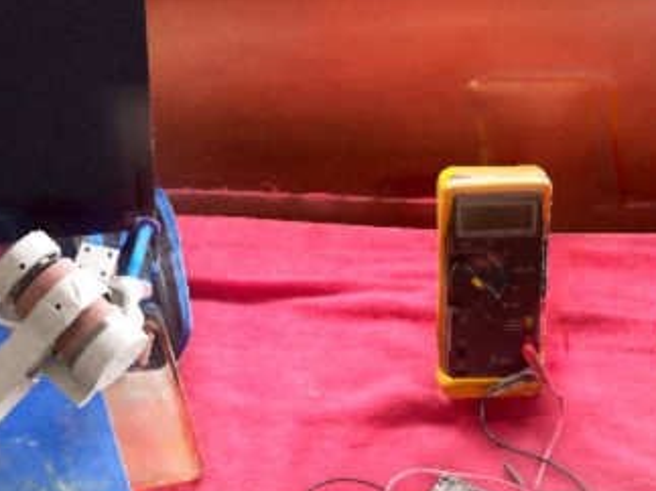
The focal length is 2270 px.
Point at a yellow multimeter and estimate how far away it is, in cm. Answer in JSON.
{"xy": [478, 329], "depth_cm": 180.3}
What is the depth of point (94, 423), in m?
1.681
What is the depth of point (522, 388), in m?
1.814
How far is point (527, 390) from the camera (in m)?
1.814
